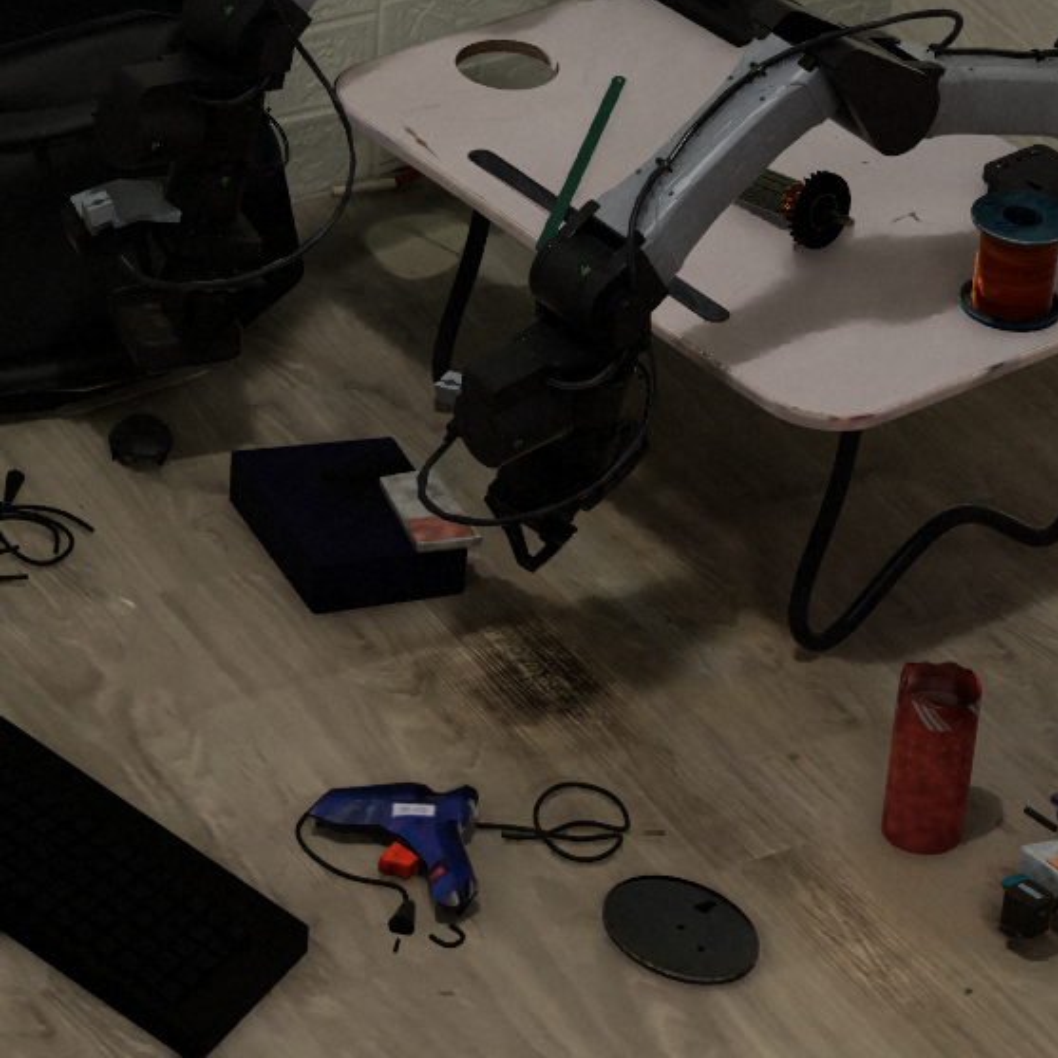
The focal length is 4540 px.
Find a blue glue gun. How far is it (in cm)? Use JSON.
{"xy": [413, 813], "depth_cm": 314.8}
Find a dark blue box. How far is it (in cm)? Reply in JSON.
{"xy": [302, 494], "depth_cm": 343.1}
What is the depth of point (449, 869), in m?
3.102
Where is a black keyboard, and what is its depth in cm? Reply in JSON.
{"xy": [75, 872], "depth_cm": 305.4}
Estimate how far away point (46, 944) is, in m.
3.007
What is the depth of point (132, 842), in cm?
309.7
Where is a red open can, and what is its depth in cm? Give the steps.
Location: (954, 707)
Edge pixels: (919, 854), (943, 663)
Apparent size = sqrt((943 - 919)^2 + (854 - 663)^2) = 193 px
Real size: about 13.7 cm
Depth = focal length * real size / apparent size = 4540 * 13.7 / 193 = 322.3 cm
